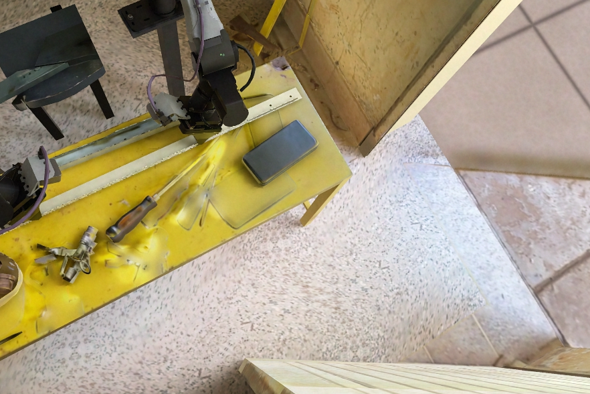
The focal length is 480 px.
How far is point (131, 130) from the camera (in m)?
1.12
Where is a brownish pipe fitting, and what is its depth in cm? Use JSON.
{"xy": [0, 283], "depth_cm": 95.0}
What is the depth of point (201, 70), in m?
0.91
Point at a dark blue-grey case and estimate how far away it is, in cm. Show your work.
Position in the image: (275, 155)
Edges: (250, 173), (309, 131)
Size in the image = sqrt((309 - 250)^2 + (173 - 131)^2) = 72 px
Actual size ≈ 17.9 cm
Distance from the camera = focal length * actual size / size in the image = 480 * 17.9 / 72 = 119.3 cm
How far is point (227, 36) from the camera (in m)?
0.88
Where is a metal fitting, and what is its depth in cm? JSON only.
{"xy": [85, 250], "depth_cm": 101.9}
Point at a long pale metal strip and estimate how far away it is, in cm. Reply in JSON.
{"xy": [142, 163], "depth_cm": 109.9}
